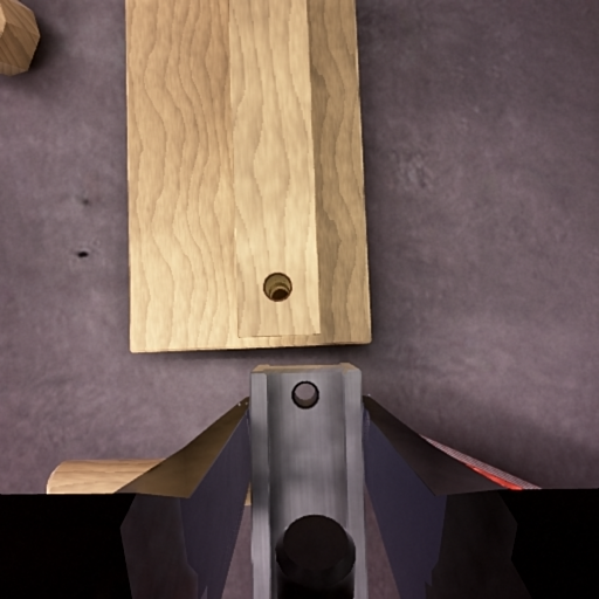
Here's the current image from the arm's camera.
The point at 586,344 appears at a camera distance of 0.193 metres.
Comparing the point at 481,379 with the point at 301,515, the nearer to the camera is the point at 301,515.
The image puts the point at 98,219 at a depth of 0.190 metres.
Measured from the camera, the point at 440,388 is 0.190 metres away.
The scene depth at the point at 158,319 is 0.172 metres.
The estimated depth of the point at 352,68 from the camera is 0.181 metres.
